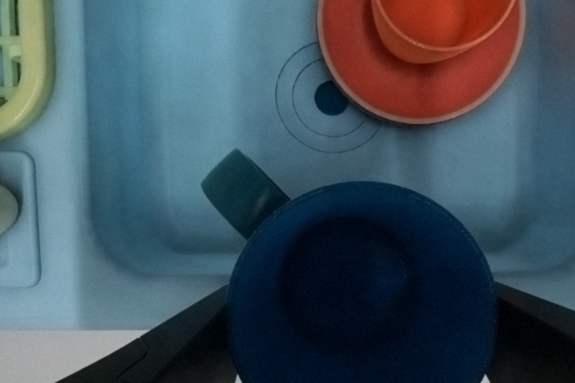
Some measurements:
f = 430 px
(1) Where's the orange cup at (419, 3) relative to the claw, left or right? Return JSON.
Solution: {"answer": "right"}
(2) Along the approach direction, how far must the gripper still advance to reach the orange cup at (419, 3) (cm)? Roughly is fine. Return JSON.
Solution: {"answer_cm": 13}
